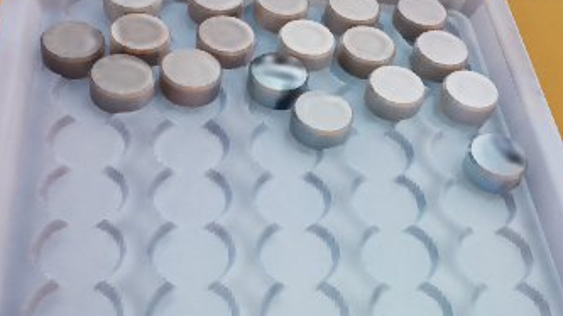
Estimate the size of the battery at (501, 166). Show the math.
True span ≈ 1.1 cm
Edge pixels: (466, 149), (522, 177)
Span in the image = √((522 - 466)² + (177 - 149)²) = 63 px
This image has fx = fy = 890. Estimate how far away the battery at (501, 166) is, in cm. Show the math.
Depth = focal length · true span / span in the image = 890 · 1.1 / 63 = 15.5 cm
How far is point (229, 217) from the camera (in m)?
0.14
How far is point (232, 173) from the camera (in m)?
0.15
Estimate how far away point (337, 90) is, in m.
0.17
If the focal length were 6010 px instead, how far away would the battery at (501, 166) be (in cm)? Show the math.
Depth = focal length · true span / span in the image = 6010 · 1.1 / 63 = 104.9 cm
